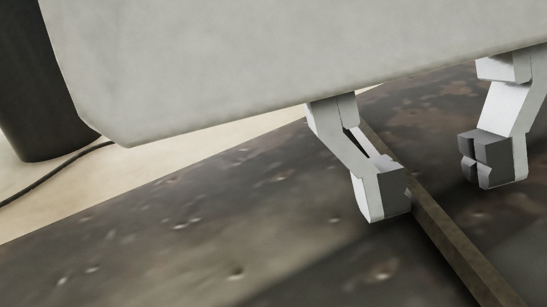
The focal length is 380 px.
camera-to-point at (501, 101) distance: 0.127 m.
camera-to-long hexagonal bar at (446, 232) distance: 0.112 m.
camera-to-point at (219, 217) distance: 0.164 m.
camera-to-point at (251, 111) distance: 0.106 m.
